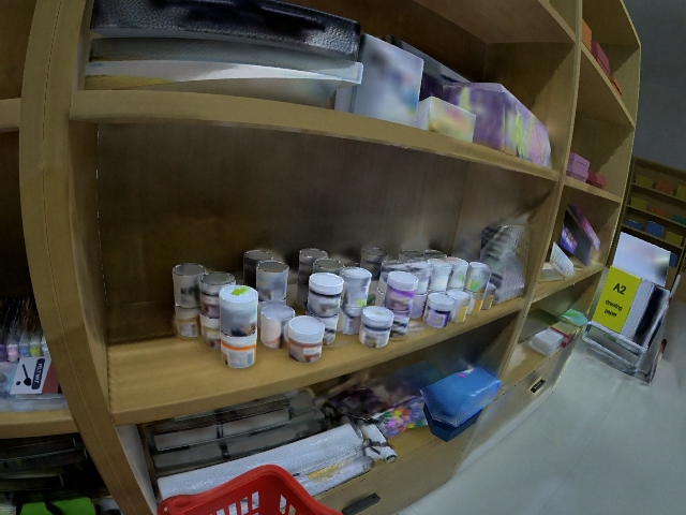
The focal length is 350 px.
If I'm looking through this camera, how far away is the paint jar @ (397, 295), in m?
0.57 m.

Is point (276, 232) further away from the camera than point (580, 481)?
No.

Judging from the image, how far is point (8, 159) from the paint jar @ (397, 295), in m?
0.70 m.

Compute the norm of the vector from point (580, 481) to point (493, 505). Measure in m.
0.48 m.

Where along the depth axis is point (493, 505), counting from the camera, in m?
0.99 m.

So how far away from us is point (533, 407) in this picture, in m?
1.47 m.

